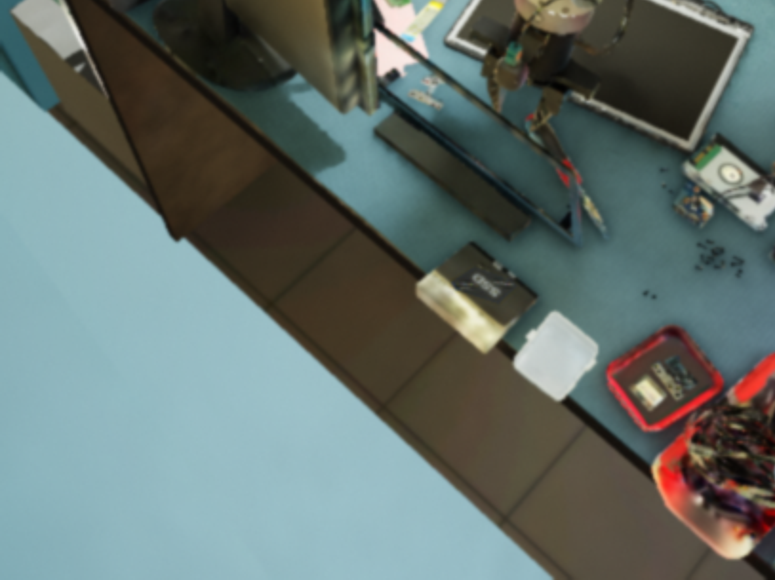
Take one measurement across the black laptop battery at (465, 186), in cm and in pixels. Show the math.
True span ≈ 20.8 cm
Edges: (383, 120), (521, 231)
Span in the image = √((521 − 383)² + (231 − 120)²) = 177 px
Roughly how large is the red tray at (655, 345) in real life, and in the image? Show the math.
True span ≈ 10.0 cm
Edges: (624, 405), (702, 352)
Span in the image = √((702 − 624)² + (405 − 352)²) = 94 px
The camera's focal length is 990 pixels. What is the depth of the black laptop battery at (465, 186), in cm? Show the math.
Depth = focal length × true span / span in the image = 990 × 20.8 / 177 = 116.3 cm
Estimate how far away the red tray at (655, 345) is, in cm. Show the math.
Depth = focal length × true span / span in the image = 990 × 10.0 / 94 = 105.3 cm
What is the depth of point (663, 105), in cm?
117.4
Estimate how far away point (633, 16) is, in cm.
123.7
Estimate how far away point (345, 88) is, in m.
1.009
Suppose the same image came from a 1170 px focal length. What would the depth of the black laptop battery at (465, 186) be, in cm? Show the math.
Depth = focal length × true span / span in the image = 1170 × 20.8 / 177 = 137.5 cm
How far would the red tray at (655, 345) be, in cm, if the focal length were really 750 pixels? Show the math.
Depth = focal length × true span / span in the image = 750 × 10.0 / 94 = 79.8 cm
